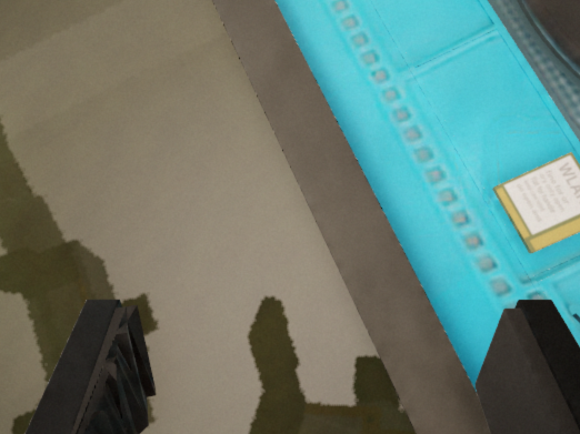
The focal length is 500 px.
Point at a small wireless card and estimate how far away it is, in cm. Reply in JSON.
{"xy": [538, 215], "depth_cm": 17.4}
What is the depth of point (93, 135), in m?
0.203
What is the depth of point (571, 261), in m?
0.171
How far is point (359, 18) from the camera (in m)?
0.205
